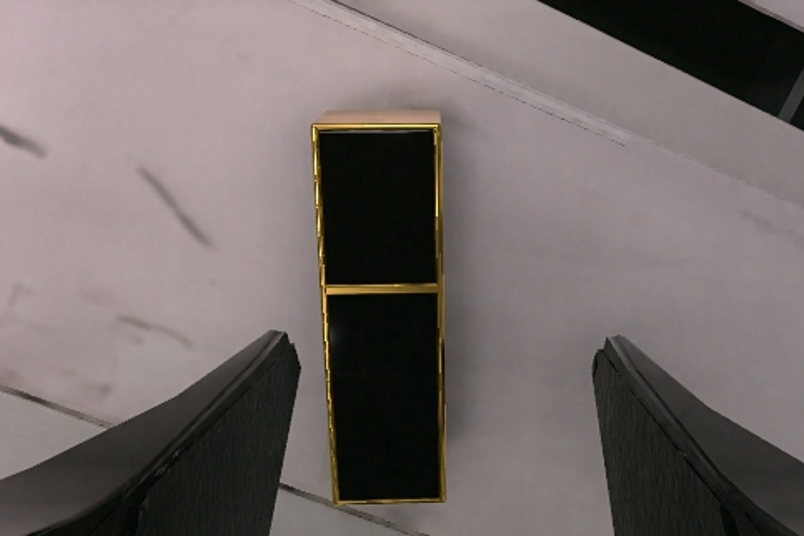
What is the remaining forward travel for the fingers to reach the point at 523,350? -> approximately 2.2 cm
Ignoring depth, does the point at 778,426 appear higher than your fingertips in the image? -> no
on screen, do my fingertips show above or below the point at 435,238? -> below
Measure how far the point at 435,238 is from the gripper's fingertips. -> approximately 2.1 cm
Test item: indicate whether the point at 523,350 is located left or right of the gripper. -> right
